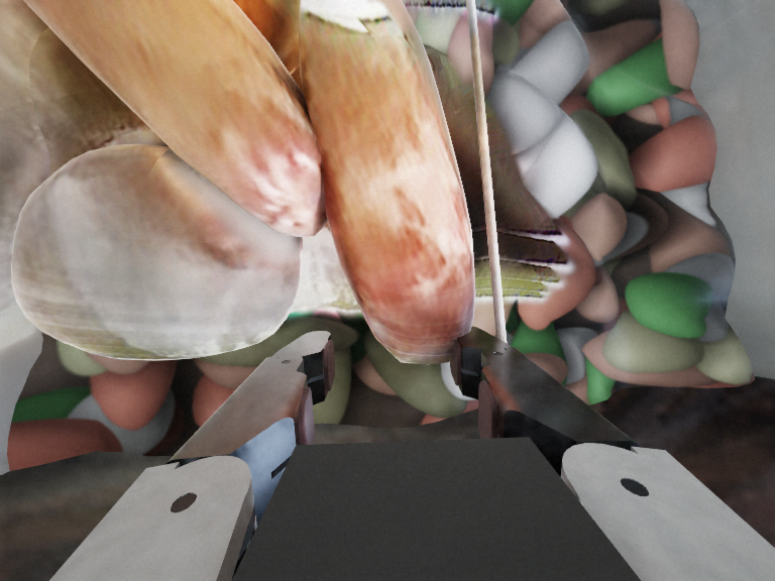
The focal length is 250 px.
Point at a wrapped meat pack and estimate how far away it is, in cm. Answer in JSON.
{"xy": [217, 109], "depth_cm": 15.1}
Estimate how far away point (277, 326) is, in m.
0.210
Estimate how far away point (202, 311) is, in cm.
17.7
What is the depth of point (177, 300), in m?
0.172
